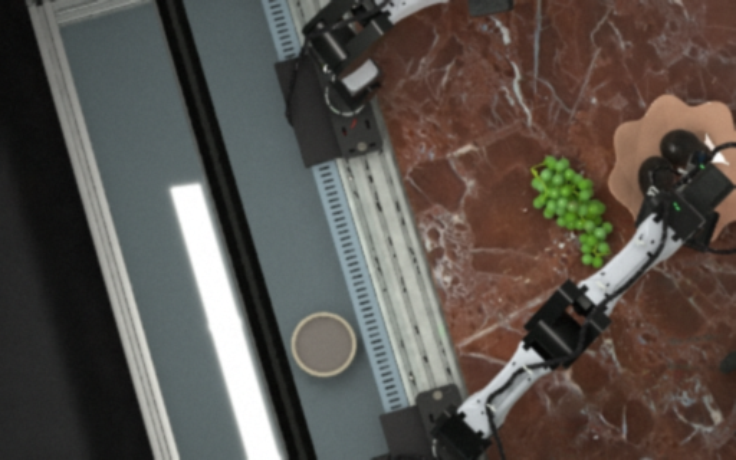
Measured in 3D, the distance from the spot at pixel [674, 33] to the round disc @ [318, 352] is 0.8 metres.
In this image, the depth of the round disc @ [318, 352] is roughly 4.0 metres.
The spot at pixel [697, 117] and the spot at pixel [345, 122] are 0.6 metres apart.
The picture puts the spot at pixel [697, 117] at a depth of 4.0 metres.
